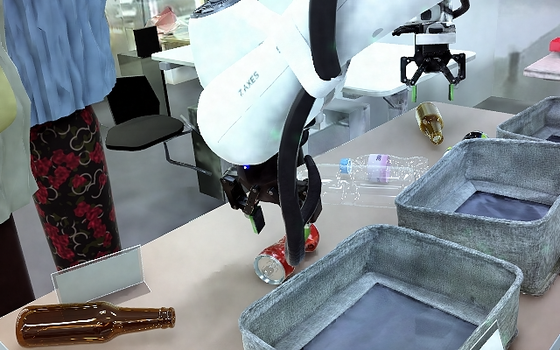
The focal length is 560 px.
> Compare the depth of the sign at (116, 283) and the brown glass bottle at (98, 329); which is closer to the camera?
The brown glass bottle
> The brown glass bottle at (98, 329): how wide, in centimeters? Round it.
5 cm
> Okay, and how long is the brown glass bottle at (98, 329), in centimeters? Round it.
20 cm
